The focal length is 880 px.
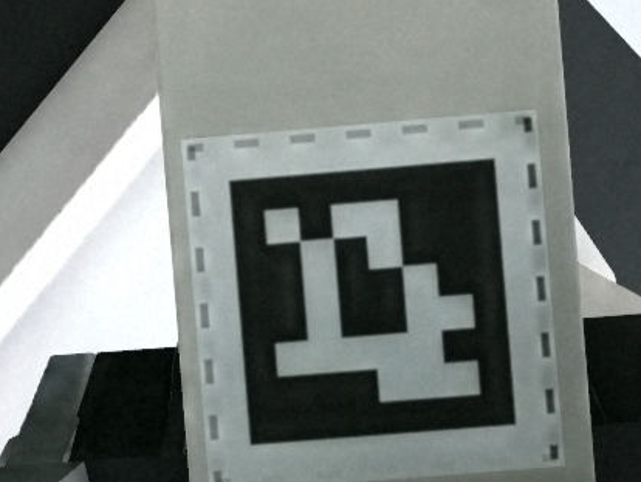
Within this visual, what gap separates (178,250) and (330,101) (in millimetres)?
16

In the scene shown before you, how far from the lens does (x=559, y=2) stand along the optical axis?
229 mm

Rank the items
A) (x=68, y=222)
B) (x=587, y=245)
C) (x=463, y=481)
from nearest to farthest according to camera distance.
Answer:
(x=463, y=481), (x=68, y=222), (x=587, y=245)

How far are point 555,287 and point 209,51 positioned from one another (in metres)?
0.031

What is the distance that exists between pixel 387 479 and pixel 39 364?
0.129 m

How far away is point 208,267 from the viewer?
6.5 centimetres

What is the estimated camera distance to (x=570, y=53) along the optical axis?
23.9 centimetres

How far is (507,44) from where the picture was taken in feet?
0.214

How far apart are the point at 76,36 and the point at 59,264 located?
0.046 meters

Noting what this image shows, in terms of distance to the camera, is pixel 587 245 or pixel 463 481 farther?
pixel 587 245

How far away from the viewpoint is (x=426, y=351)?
64 mm

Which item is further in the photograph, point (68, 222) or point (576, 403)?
point (68, 222)

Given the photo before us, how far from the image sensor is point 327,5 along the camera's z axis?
0.066 m

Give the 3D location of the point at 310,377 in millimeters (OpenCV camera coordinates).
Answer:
(-1, 10, 64)

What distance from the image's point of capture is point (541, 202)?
6.5 centimetres

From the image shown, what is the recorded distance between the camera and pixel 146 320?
0.613ft

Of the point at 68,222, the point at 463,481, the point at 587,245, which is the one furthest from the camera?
the point at 587,245

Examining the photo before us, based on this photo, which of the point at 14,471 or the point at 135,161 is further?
the point at 135,161

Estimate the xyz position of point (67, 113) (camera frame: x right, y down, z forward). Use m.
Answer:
(-0.044, -0.022, 0.154)

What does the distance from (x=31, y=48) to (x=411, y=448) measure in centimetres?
12.2

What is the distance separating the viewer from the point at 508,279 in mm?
65

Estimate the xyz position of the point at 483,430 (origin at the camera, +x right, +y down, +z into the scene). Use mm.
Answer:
(12, 14, 64)
